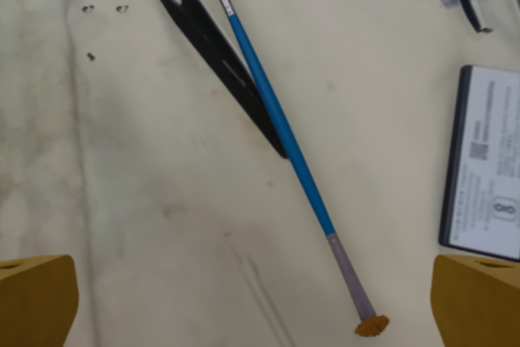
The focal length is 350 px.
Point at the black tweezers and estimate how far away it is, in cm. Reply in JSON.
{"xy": [248, 98], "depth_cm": 14.8}
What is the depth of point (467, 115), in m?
0.141
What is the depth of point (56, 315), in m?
0.073
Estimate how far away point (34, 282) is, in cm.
6.6
